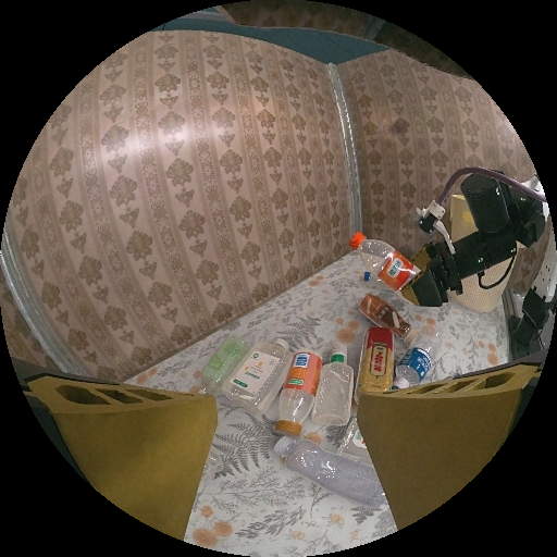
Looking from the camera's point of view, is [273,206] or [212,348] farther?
[273,206]

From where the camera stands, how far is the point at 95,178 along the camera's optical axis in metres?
0.239

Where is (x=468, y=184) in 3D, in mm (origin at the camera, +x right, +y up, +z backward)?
(230, 114, -131)

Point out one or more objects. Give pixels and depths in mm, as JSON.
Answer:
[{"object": "clear bluish plastic bottle", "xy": [336, 482], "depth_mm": 129}]

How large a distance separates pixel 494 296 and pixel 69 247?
42.41 inches

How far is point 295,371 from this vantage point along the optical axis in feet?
0.986

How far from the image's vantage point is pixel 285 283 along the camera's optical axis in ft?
2.234

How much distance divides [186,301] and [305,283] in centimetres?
39.2

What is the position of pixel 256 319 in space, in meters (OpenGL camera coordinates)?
(-0.063, -0.116, -0.535)

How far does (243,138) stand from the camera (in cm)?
42.8

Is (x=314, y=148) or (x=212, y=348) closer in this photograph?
(x=212, y=348)

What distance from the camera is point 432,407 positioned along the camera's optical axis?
0.024 meters

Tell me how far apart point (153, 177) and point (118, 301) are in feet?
0.998

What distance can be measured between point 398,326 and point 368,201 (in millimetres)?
622

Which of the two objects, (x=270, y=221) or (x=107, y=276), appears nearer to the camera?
(x=107, y=276)

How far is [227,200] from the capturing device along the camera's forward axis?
46.7cm

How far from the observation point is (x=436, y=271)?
0.644 feet

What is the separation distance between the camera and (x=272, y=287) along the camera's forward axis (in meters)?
0.648
